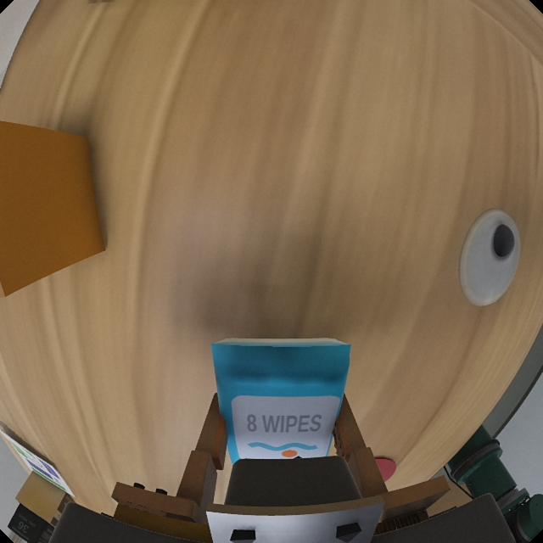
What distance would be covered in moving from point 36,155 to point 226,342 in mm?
124

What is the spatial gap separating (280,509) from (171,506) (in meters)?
0.050

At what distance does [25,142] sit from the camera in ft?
0.217

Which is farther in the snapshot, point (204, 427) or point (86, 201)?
point (86, 201)

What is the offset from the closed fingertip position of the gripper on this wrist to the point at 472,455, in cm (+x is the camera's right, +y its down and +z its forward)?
(44.1, 34.3, 22.9)

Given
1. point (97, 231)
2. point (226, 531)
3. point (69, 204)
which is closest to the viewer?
point (226, 531)

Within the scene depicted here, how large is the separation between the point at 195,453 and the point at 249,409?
0.028m

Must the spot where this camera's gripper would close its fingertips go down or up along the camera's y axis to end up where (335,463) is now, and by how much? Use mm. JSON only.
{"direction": "up", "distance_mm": 26}

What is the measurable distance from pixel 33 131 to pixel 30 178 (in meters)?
0.024

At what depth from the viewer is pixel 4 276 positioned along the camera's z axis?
60 mm

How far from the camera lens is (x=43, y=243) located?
84mm

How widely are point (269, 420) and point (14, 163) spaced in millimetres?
155

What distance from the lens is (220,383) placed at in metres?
0.091

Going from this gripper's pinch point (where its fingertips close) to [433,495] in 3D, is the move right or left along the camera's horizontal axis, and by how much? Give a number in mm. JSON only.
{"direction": "right", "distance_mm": 47}

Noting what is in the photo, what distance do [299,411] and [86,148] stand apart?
17.8 centimetres

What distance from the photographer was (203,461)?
73 mm

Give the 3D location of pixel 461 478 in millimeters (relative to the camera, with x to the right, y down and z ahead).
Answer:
(434, 475, 336)

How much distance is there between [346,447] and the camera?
0.082 m

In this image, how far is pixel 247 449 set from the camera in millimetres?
102

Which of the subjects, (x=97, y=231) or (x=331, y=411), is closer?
(x=331, y=411)

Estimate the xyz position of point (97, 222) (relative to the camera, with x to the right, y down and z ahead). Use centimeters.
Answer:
(-10.3, -2.9, 12.8)

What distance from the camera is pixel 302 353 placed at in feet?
0.302

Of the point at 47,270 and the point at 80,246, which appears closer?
the point at 47,270

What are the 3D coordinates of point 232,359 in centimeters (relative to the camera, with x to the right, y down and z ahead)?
(-1.4, 3.2, 9.0)

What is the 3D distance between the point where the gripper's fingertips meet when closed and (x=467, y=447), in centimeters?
61.8

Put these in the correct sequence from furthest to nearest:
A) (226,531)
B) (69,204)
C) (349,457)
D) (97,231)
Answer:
(97,231), (69,204), (349,457), (226,531)

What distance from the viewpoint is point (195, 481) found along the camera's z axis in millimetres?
64
